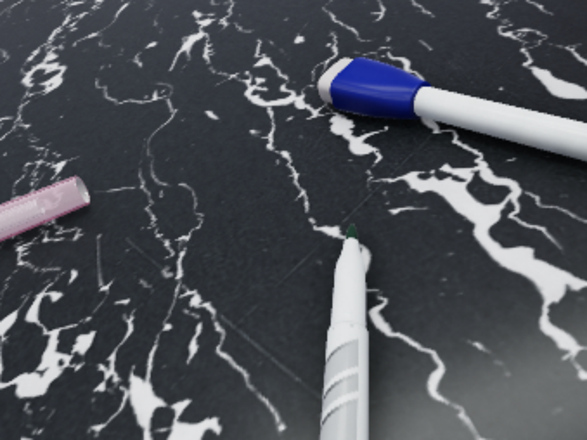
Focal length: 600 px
(1) ok so the white marker at (483, 116) and the spot at (355, 340), which one is further away from the camera in this shot
Solution: The white marker at (483, 116).
(2) Camera-to-spot at (374, 269) range?
Solution: 16.4 centimeters.
(3) I need the actual distance from the white marker at (483, 116) to the spot at (355, 340), not the on-screen one.
Solution: 8.4 centimeters.
(4) What's the range from the camera to the spot at (477, 193)?
Solution: 17.2 centimeters.
(5) Looking at this photo, what's the depth of the spot at (14, 390)?
Solution: 17.3 centimeters.
(6) i need the depth for the spot at (393, 78)
Solution: 20.2 centimeters.
(7) In this photo, does the spot at (148, 279) lie less than 8 centimeters from the point the shot was taken from?
Solution: No.
(8) For this image, determine the depth of the spot at (122, 274).
Solution: 19.4 centimeters.
